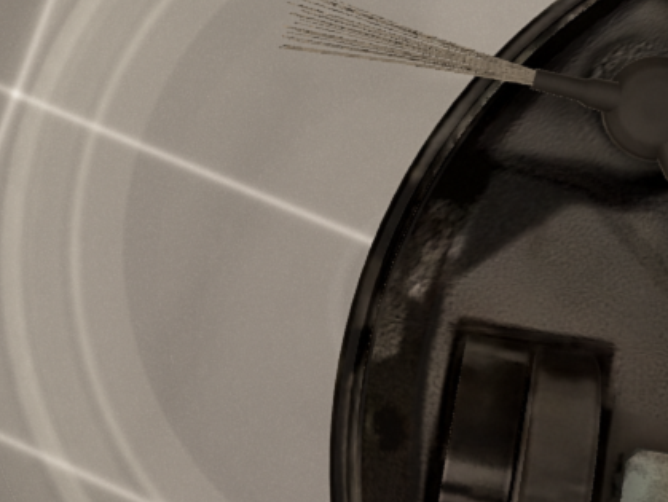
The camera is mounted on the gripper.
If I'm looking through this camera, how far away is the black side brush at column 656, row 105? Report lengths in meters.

Roughly 0.280 meters.

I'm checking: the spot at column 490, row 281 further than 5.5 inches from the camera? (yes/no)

Yes.

